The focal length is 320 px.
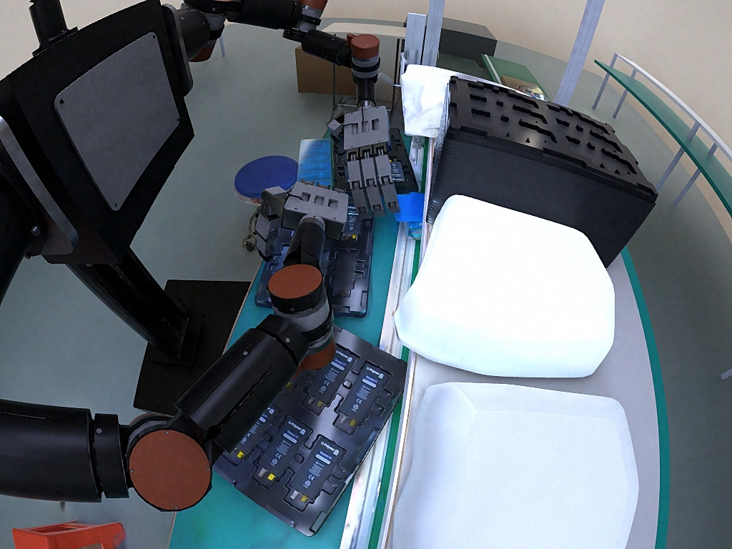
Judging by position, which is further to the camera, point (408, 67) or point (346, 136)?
point (346, 136)

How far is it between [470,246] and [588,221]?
0.23m

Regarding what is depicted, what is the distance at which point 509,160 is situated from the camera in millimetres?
355

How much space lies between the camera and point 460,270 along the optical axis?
0.30 m

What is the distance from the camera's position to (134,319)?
26.35 inches

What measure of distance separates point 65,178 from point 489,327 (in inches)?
18.31

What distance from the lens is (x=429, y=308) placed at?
0.30 metres

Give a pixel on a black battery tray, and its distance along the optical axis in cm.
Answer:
(378, 412), 48.9 cm

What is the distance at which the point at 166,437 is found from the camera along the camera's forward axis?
0.23 meters

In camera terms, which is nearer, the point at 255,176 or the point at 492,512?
the point at 492,512

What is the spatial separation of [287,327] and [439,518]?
9.70 inches

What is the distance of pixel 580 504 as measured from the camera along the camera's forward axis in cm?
17.4

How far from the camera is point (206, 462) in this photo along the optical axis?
0.825ft

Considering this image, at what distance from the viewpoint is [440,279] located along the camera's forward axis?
30.1cm

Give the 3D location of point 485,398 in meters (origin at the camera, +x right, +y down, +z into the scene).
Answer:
(0.099, 0.103, 0.239)

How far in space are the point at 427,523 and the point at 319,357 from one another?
25.6 centimetres

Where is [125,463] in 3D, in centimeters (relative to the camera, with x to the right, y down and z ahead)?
(-26.0, 20.4, 23.4)

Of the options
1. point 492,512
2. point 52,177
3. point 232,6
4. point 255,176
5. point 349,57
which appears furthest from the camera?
point 255,176
